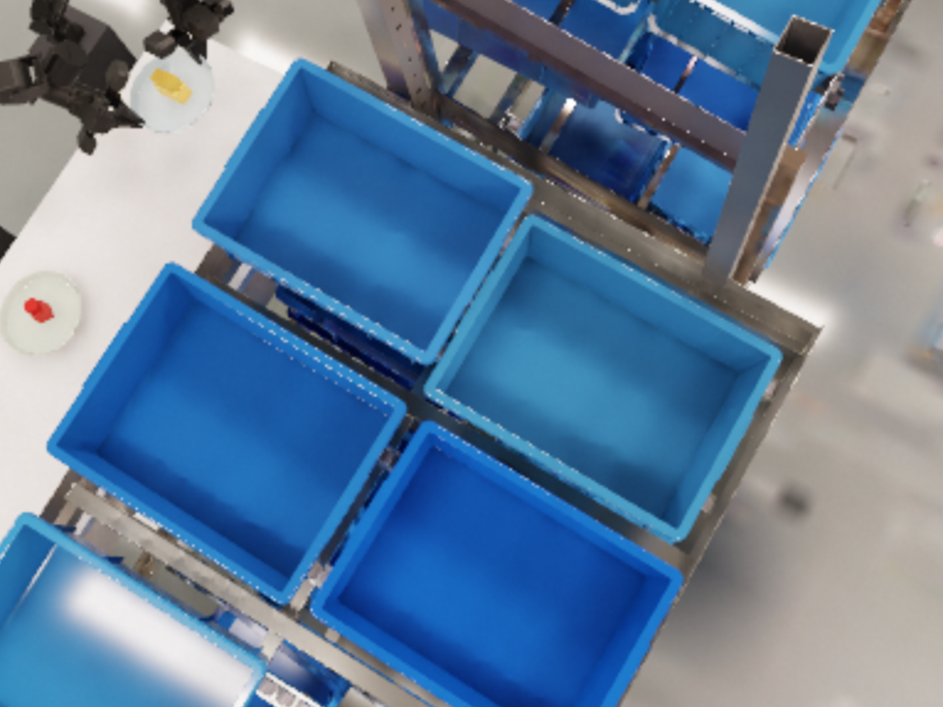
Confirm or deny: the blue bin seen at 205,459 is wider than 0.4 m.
Yes
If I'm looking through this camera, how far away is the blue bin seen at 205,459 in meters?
Roughly 1.77 m
